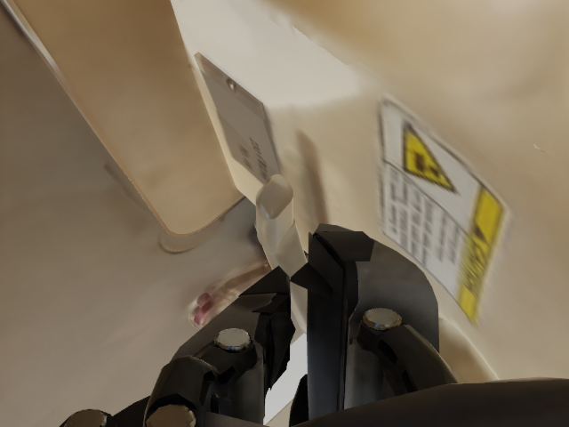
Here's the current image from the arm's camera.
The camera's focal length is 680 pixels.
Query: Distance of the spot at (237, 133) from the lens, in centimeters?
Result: 23.7 cm.
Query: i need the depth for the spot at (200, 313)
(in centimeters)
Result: 32.2 cm.
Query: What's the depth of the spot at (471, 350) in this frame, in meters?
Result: 0.191 m.
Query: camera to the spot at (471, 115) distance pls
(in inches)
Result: 5.2 in.
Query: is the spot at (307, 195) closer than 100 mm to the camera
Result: No.
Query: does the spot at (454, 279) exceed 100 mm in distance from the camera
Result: Yes.
